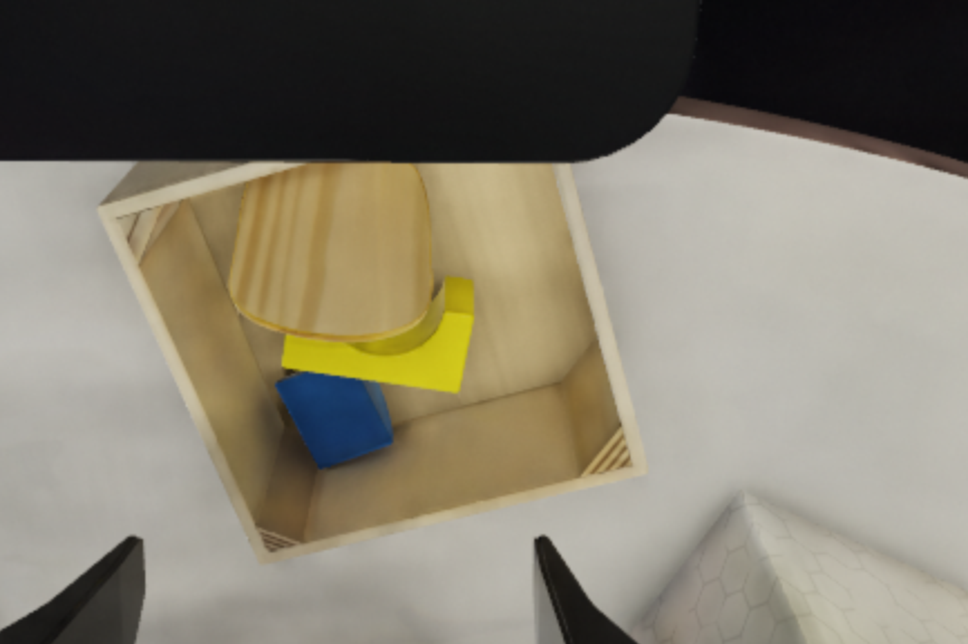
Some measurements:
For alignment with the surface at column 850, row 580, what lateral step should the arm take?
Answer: right: 6.6 in
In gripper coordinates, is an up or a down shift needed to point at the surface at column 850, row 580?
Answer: down
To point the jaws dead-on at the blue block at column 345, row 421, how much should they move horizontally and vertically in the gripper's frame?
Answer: left: 0.6 in; down: 0.8 in
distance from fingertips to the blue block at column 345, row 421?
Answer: ~6.4 in
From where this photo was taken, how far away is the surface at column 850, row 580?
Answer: ~14.4 in
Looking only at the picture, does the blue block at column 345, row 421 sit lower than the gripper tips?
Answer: no
